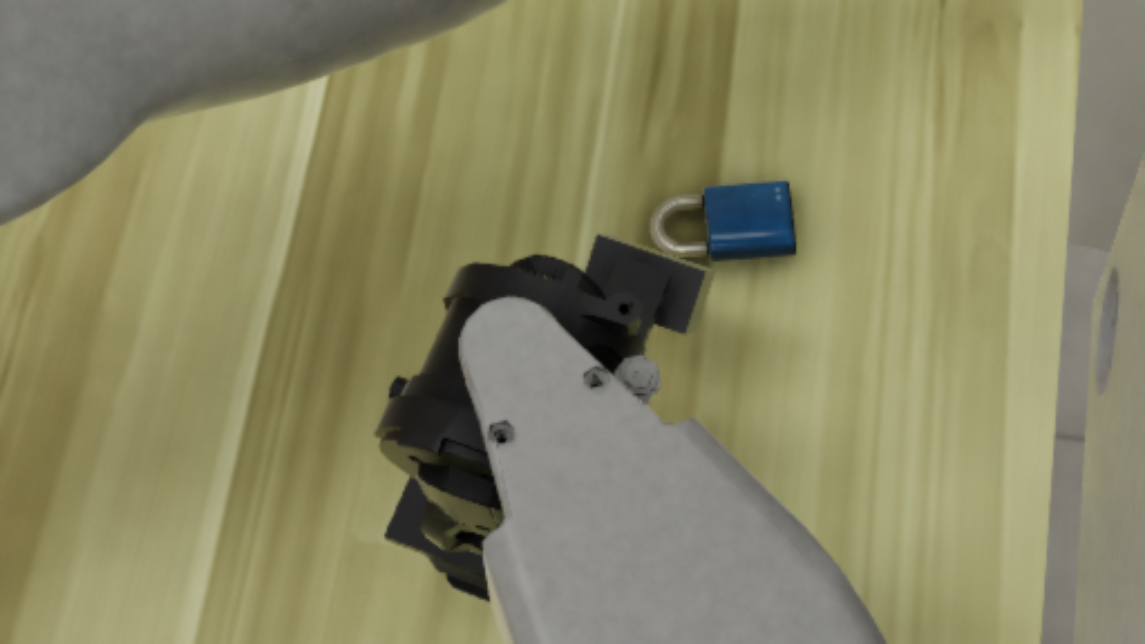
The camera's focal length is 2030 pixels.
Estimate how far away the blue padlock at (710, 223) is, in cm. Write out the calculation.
Actual size ~ 6.0 cm
Opposite edges: (650, 228), (793, 217)
Apparent size = sqrt((793 - 650)**2 + (228 - 217)**2) = 143 px
Depth = focal length * actual size / apparent size = 2030 * 6.0 / 143 = 85.2 cm
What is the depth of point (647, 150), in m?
0.891
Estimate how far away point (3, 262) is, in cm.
88.8
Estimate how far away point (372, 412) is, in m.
0.843
